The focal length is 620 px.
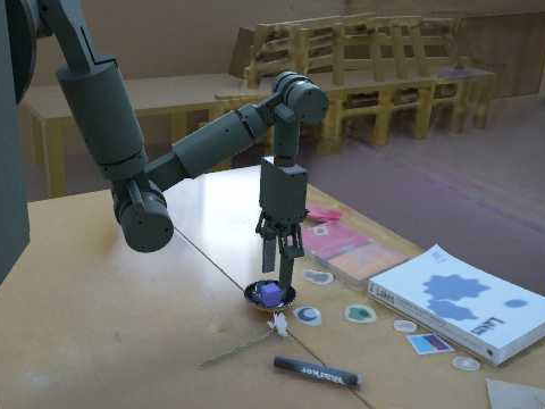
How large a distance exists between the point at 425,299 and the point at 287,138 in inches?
15.88

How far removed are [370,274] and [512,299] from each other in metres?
0.269

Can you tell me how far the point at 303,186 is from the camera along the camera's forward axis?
1.046 m

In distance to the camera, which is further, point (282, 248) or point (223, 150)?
point (282, 248)

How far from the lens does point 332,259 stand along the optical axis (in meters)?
1.311

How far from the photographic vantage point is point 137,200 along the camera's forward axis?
838 mm

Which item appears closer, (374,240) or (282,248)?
(282,248)

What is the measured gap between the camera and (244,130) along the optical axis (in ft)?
3.093

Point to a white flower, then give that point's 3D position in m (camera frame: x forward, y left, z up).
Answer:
(281,318), at (1.079, -0.015, -0.197)

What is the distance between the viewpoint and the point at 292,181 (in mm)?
1030

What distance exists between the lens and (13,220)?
0.525 m

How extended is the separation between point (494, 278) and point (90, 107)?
33.61 inches

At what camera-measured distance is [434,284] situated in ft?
3.957

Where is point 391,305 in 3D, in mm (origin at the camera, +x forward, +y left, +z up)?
(1183, -224, -190)

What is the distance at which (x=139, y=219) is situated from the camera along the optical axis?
84.8 centimetres

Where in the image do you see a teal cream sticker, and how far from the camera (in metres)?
(365,311), 1.170 metres

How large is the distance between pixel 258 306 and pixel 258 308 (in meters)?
0.012

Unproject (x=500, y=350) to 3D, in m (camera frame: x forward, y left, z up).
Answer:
(1.029, -0.374, -0.239)

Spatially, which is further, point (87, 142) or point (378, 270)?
point (378, 270)
